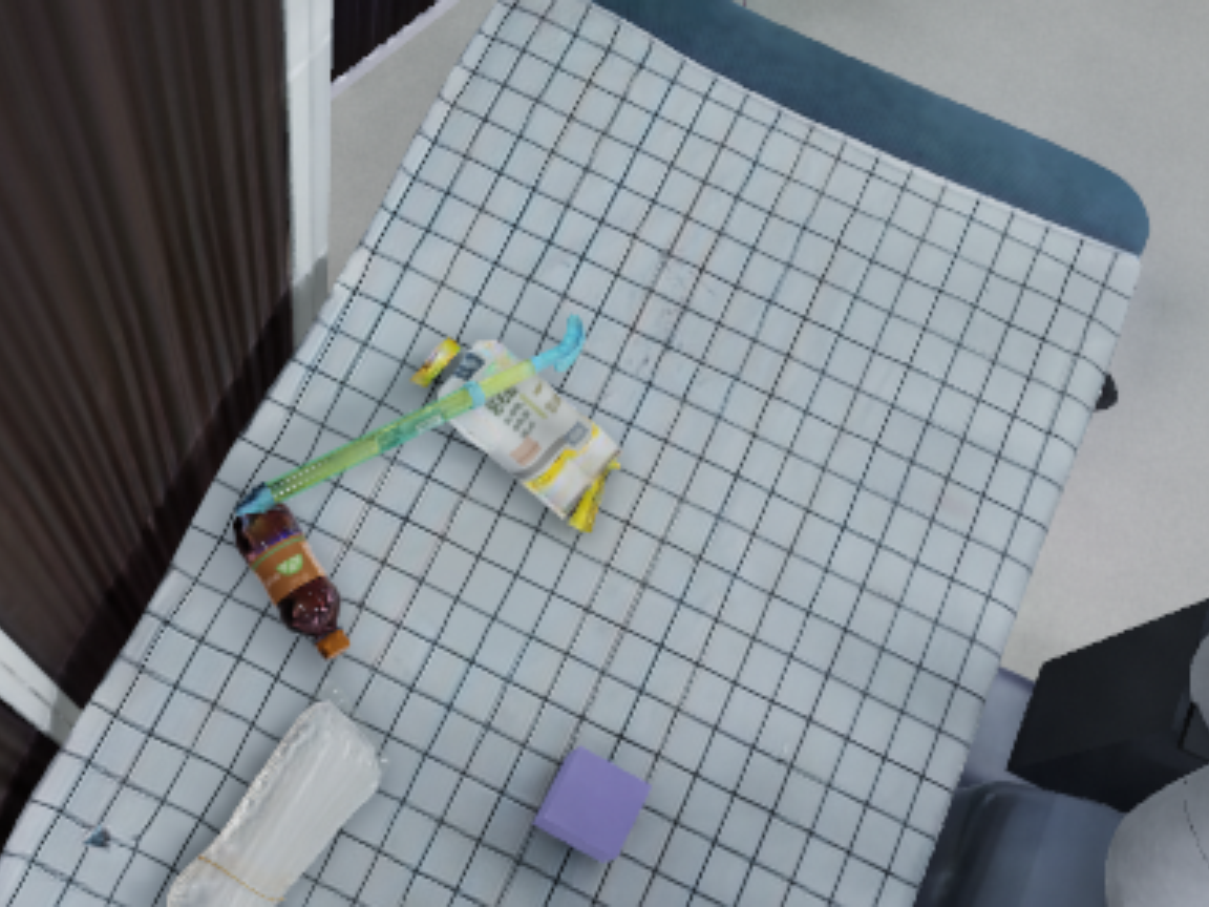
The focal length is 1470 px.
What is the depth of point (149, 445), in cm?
129.6
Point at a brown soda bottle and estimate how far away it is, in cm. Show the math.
Position in the image: (300, 574)
Endpoints: (254, 513), (327, 635)
Span in pixels = sqrt((327 - 254)^2 + (635 - 513)^2) = 142 px
Physical span ≈ 12.6 cm
Depth = focal length * physical span / span in pixels = 1470 * 12.6 / 142 = 130.4 cm
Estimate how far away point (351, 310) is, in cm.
143.8
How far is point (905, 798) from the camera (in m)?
1.324
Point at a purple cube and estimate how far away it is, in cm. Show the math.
Position in the image: (587, 814)
Endpoints: (570, 845), (614, 765)
Span in pixels = sqrt((614 - 570)^2 + (845 - 765)^2) = 91 px
Physical span ≈ 7.7 cm
Depth = focal length * physical span / span in pixels = 1470 * 7.7 / 91 = 124.4 cm
